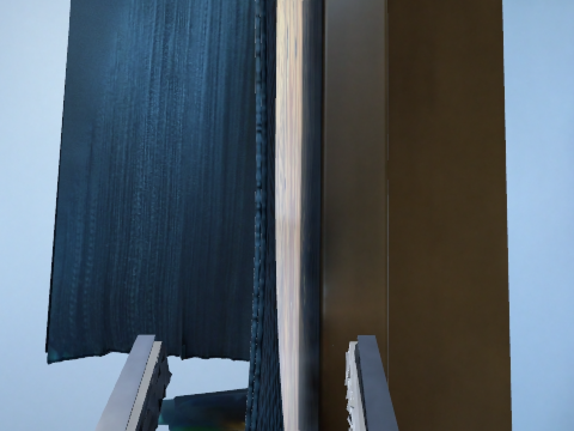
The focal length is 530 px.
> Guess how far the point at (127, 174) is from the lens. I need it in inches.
19.2 inches
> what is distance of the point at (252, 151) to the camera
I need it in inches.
19.7 inches
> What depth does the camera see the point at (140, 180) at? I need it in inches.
19.2 inches
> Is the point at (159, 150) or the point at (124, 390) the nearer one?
the point at (124, 390)
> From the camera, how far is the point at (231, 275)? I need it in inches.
19.1 inches
